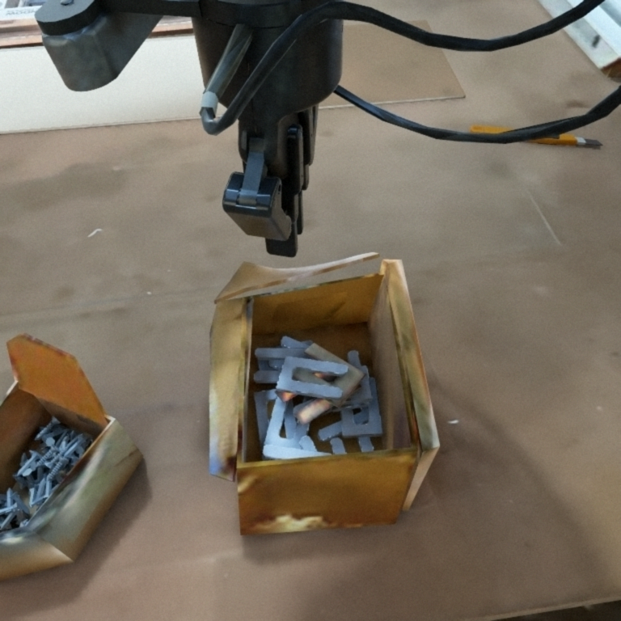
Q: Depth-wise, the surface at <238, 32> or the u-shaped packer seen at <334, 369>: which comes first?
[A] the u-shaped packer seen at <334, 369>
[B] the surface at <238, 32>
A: [B] the surface at <238, 32>
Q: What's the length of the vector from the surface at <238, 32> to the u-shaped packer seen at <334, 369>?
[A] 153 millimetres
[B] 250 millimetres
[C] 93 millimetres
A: [B] 250 millimetres
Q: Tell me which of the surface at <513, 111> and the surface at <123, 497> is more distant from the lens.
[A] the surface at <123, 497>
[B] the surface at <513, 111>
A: [B] the surface at <513, 111>
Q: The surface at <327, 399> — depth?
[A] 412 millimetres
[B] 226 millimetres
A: [A] 412 millimetres
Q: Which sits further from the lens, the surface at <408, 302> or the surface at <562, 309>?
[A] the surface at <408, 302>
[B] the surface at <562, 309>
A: [B] the surface at <562, 309>
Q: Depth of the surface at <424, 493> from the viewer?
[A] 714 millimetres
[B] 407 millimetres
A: [B] 407 millimetres
